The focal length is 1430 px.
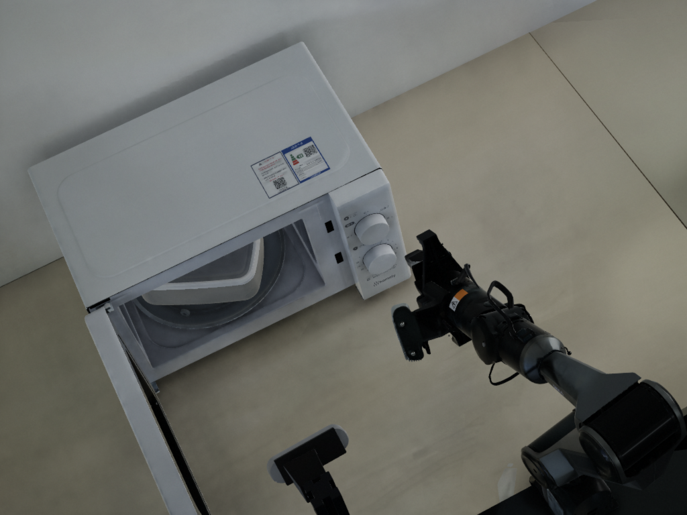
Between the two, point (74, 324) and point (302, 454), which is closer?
point (302, 454)

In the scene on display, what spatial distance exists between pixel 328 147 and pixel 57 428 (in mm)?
577

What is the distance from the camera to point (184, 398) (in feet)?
6.803

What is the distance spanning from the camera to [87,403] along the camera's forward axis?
209.7 centimetres

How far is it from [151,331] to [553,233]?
1.993 ft

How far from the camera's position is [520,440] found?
1948 millimetres

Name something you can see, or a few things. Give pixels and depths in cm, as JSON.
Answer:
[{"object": "white microwave", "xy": [287, 128], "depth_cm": 197.9}]

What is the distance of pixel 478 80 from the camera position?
2.300 metres

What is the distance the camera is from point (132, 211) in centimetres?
194.5

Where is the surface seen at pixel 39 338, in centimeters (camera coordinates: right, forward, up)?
(-46.0, 217.4, -12.4)

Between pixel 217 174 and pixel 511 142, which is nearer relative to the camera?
pixel 217 174

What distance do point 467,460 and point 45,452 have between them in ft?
1.999

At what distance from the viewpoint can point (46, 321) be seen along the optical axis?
2.189 m

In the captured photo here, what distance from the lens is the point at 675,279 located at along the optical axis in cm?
204.2

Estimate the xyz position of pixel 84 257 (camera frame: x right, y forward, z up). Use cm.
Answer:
(-34.7, 191.7, 0.0)

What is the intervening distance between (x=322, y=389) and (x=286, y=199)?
299 mm

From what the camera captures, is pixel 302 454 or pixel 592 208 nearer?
pixel 302 454

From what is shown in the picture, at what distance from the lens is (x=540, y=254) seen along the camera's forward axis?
210.3 cm
